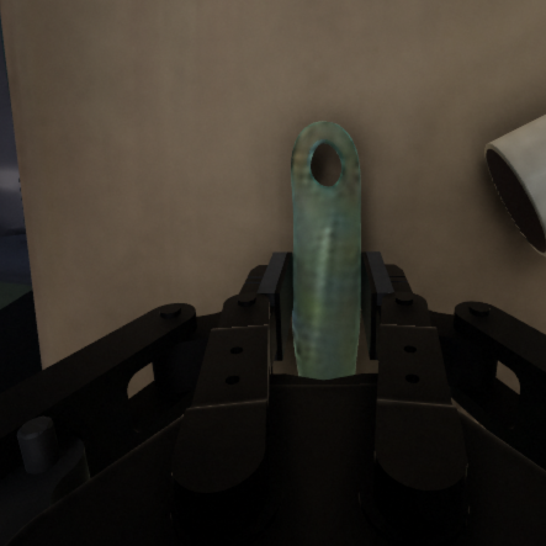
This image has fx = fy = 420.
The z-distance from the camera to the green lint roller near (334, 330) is 156 mm.
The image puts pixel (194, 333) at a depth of 113 mm.
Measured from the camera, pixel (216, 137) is 165 mm away.
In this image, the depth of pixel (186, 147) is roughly 169 mm.
